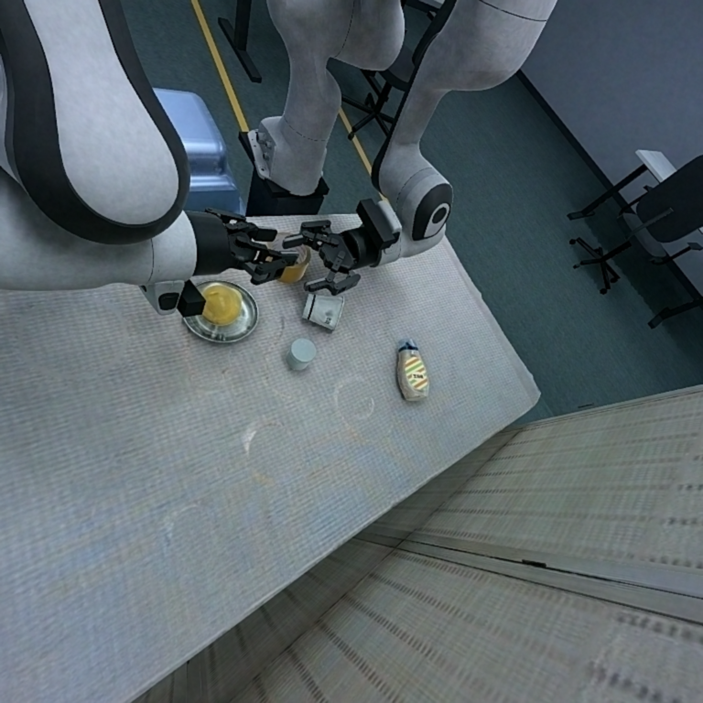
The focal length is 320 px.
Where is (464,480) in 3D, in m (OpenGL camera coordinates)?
(0.296, -0.336, -0.836)

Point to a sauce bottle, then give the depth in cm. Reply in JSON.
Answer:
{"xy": [415, 383], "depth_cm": 70.2}

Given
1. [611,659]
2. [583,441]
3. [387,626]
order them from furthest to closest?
[583,441] > [387,626] > [611,659]

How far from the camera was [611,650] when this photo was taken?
11.91 inches

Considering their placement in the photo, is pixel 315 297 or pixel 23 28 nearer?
pixel 23 28

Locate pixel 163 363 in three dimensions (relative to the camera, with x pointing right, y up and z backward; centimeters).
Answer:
(-32.1, -2.1, -54.5)

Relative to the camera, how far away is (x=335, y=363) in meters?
0.683

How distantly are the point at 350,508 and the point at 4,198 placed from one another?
58.2 cm

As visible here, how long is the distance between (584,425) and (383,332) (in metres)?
0.503

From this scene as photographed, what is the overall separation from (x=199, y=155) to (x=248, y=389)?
0.572 metres

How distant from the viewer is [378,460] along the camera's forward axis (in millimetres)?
635

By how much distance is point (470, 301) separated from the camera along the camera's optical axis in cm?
96.1

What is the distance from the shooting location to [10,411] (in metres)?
0.442

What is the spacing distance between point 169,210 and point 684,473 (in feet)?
2.255

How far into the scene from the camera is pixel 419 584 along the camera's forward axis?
0.555 meters

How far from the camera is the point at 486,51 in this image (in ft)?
1.260

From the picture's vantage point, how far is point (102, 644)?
0.391 m

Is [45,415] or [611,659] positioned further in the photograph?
[45,415]

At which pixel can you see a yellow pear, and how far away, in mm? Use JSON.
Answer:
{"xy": [217, 303], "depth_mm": 553}
